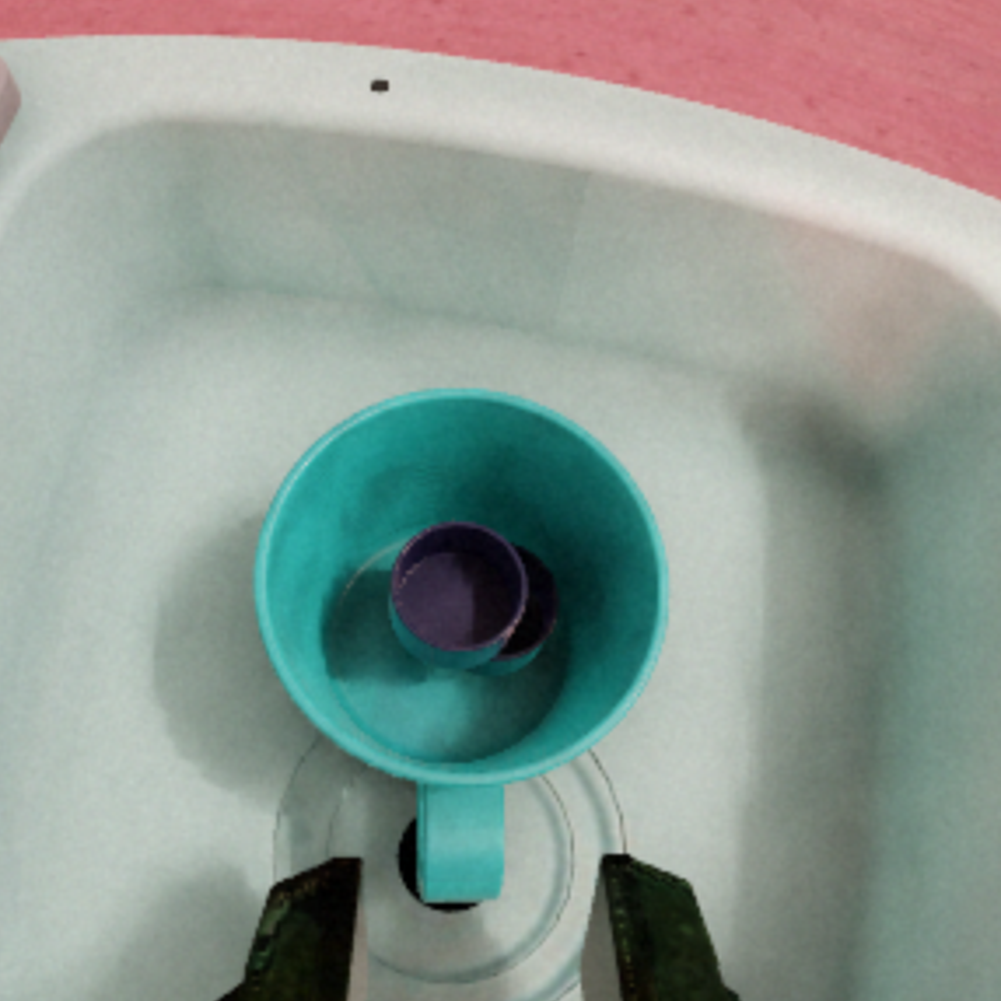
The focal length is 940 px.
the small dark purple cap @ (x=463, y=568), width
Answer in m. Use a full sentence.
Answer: The small dark purple cap @ (x=463, y=568) is roughly 0.023 metres across.
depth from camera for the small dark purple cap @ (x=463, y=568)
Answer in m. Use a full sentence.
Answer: The small dark purple cap @ (x=463, y=568) appears at a camera distance of 0.163 metres.
